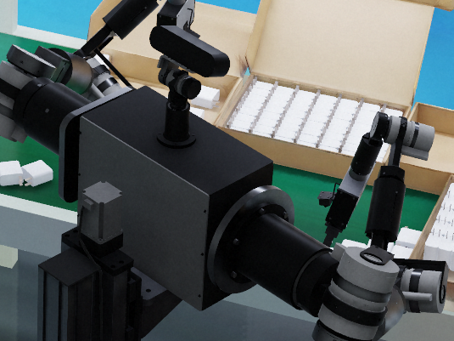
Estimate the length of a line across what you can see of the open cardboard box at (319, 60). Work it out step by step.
True size ~ 39.5 cm
Endpoints: (248, 42), (417, 85)
Apparent size = sqrt((417 - 248)**2 + (85 - 42)**2) = 174 px
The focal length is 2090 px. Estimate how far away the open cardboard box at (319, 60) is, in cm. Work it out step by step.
Distance from the camera = focal length * true size / apparent size = 2090 * 39.5 / 174 = 474.5 cm
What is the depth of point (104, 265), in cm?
364.6
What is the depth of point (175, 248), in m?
3.693
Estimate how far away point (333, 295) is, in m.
3.488
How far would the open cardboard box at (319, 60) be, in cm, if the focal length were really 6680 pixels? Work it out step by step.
Distance from the camera = focal length * true size / apparent size = 6680 * 39.5 / 174 = 1516.4 cm
